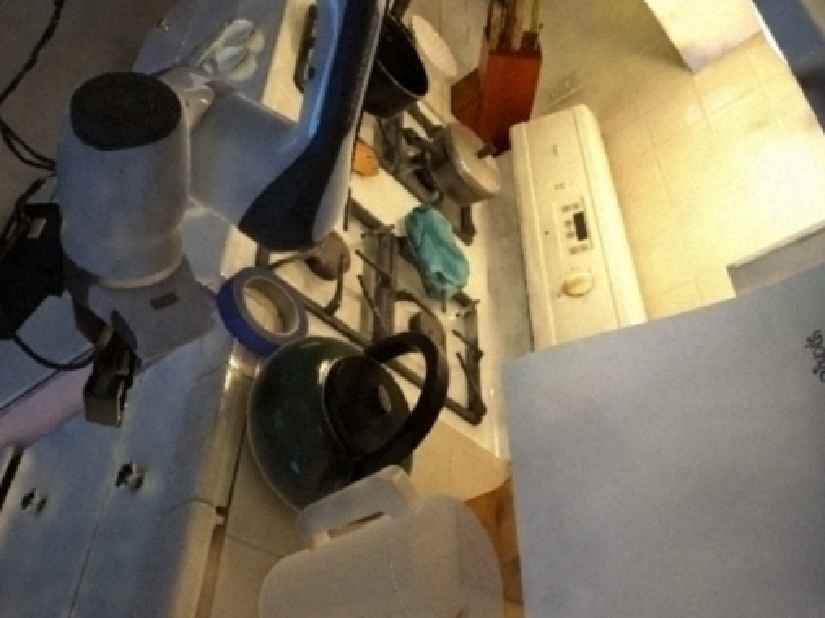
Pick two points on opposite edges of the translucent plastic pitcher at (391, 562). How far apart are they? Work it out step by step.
Real span ≈ 22.0 cm
Opposite edges: (260, 595), (489, 539)
Span in the image = √((489 - 260)² + (595 - 539)²) = 236 px
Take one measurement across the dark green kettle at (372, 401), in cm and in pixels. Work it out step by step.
Real span ≈ 21.1 cm
Opposite edges: (250, 441), (450, 376)
Span in the image = √((450 - 250)² + (441 - 376)²) = 210 px
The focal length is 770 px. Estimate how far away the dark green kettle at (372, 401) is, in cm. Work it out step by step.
Depth = focal length × real span / span in the image = 770 × 21.1 / 210 = 77.4 cm
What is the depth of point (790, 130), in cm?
131.6
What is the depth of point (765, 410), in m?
0.730
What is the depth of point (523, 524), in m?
0.795
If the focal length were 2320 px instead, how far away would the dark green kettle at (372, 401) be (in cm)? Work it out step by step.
Depth = focal length × real span / span in the image = 2320 × 21.1 / 210 = 233.1 cm
